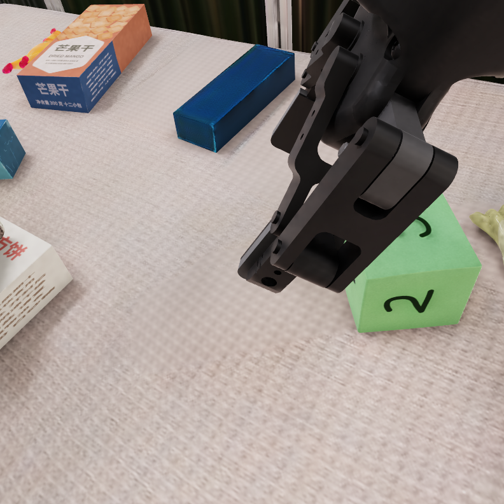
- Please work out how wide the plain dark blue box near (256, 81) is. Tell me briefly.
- About 65 mm, judging by the image.
